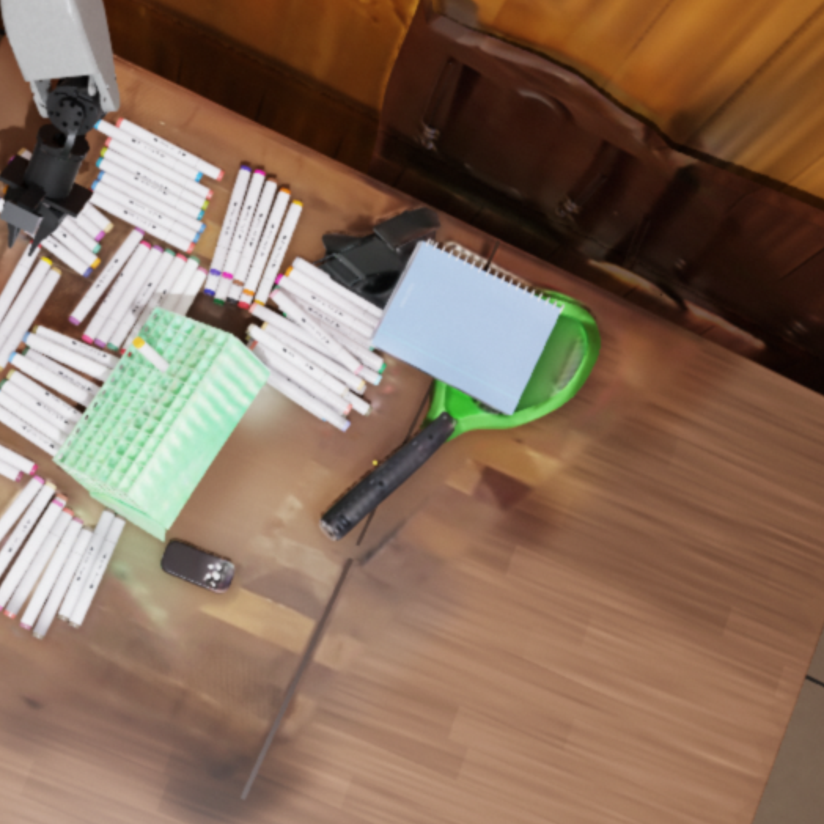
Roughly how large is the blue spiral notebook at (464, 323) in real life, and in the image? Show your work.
Physical span ≈ 21.0 cm
Edge pixels: (394, 289), (537, 360)
Apparent span = √((537 − 394)² + (360 − 289)²) = 160 px
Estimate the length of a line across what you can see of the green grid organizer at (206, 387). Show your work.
Physical span ≈ 25.6 cm
Edge pixels: (105, 504), (218, 328)
Apparent span = √((218 − 105)² + (504 − 328)²) = 209 px
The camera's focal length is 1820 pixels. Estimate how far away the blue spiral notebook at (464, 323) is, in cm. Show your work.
Depth = focal length × physical span / apparent span = 1820 × 21.0 / 160 = 238.9 cm
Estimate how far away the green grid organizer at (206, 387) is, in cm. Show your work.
Depth = focal length × physical span / apparent span = 1820 × 25.6 / 209 = 222.9 cm
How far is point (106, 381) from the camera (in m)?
2.241
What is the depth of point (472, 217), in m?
2.876
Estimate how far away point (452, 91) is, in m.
2.496
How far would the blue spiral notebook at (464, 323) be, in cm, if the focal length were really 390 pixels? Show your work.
Depth = focal length × physical span / apparent span = 390 × 21.0 / 160 = 51.2 cm
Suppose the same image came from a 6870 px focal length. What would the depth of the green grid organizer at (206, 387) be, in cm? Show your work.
Depth = focal length × physical span / apparent span = 6870 × 25.6 / 209 = 841.5 cm
